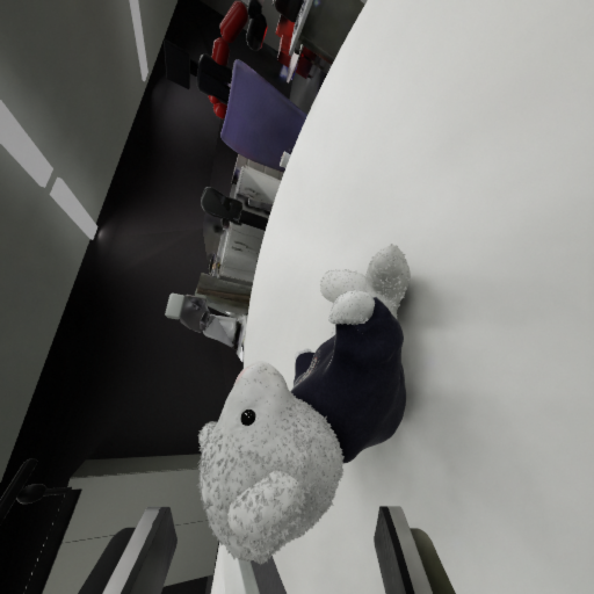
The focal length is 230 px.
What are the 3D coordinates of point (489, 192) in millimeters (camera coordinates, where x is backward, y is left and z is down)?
(-212, -175, -95)

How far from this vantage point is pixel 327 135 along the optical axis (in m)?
0.605

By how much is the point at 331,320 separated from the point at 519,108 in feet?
0.815

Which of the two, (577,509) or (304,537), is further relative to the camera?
(304,537)

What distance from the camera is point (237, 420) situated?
6.22 inches

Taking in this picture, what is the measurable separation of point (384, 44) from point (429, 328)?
54.3 cm

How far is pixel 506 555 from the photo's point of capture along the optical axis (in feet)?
0.508

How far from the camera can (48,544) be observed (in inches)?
24.13

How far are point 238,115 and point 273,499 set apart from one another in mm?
1831

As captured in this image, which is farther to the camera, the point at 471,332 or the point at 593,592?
the point at 471,332

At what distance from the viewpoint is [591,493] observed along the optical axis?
5.11 inches

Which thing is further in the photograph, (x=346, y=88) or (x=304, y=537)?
(x=346, y=88)

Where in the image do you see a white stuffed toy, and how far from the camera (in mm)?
(317, 430), 162 mm

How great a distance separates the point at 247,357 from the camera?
0.880m

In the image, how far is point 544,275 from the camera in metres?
0.166

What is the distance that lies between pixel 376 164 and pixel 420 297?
0.252 metres

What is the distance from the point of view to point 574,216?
0.158 m

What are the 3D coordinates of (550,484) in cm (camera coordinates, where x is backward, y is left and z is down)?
(-14.4, -15.6, 11.5)
